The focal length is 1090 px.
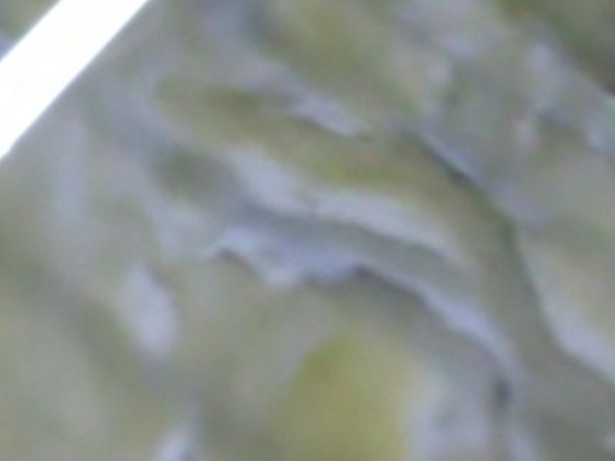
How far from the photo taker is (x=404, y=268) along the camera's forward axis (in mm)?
236

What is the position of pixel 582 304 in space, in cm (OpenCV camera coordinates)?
(5.9, 1.6, 23.3)

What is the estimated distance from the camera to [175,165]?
0.24 metres

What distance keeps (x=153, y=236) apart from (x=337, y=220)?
4.0 centimetres

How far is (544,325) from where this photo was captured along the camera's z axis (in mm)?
231

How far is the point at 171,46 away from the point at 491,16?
0.08 metres

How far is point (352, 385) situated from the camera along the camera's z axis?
0.23 m

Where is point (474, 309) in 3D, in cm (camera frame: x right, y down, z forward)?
(3.6, 1.7, 23.3)

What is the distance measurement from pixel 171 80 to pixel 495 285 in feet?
0.29

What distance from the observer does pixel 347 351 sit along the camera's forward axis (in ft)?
0.75

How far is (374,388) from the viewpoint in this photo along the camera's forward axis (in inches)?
8.93

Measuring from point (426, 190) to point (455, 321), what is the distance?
3.1cm

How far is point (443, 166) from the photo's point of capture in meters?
0.24

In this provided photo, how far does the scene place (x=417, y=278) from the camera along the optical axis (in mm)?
235

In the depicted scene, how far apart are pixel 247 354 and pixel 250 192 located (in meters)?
0.04

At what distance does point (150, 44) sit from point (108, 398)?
0.08 m

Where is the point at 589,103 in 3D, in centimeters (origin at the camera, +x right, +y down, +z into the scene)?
(6.5, -2.9, 24.9)

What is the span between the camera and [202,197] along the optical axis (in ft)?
0.79
